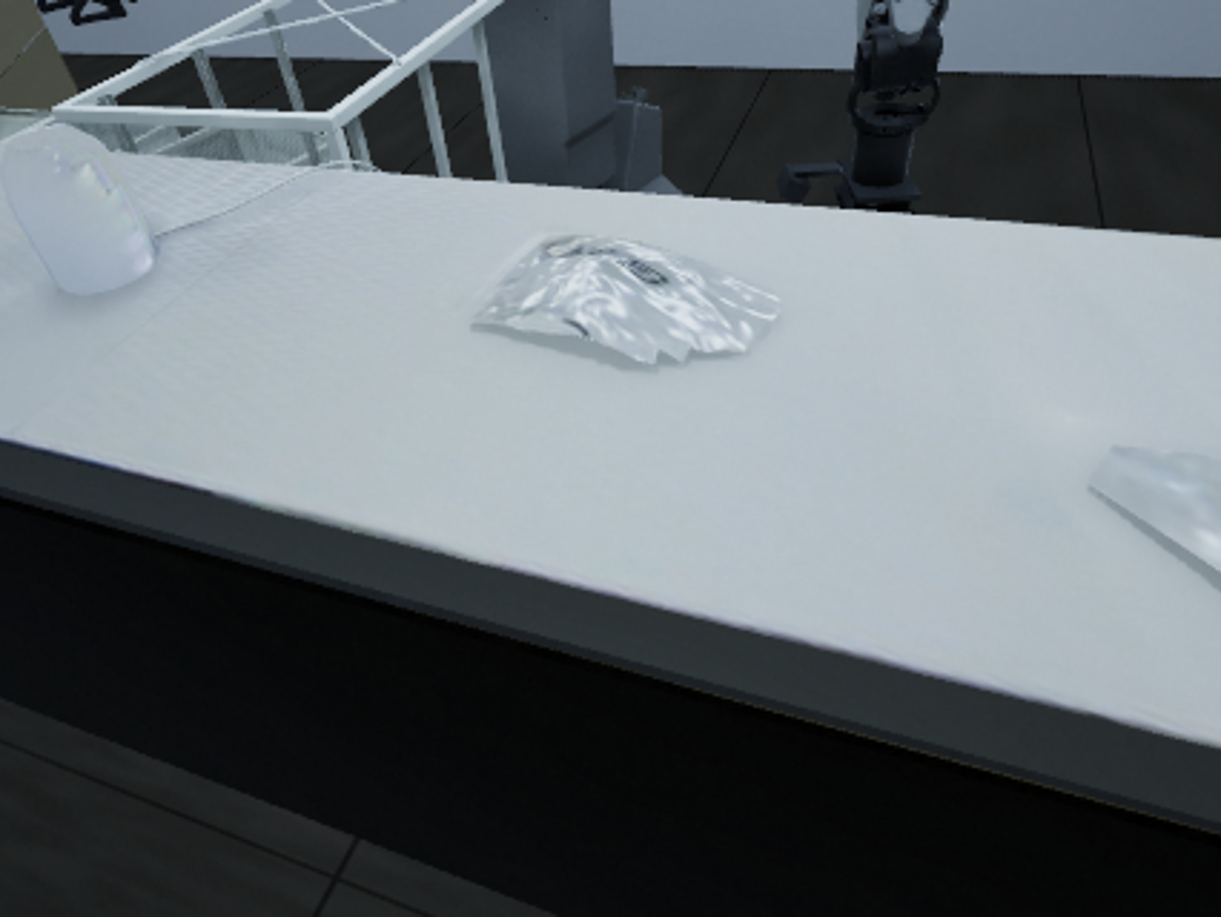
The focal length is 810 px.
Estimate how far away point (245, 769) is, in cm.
126.8
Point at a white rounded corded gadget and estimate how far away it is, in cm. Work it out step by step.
Position in the image: (55, 190)
Edge pixels: (26, 233), (128, 182)
Apparent span = √((128 - 26)² + (233 - 182)²) = 114 px
Physical span ≈ 6.2 cm
Distance from the camera = focal length · physical span / apparent span = 810 · 6.2 / 114 = 44.1 cm
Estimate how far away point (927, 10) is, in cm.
75.3
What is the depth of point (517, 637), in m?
0.698
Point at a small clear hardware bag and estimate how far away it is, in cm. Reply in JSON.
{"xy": [629, 293], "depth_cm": 40.4}
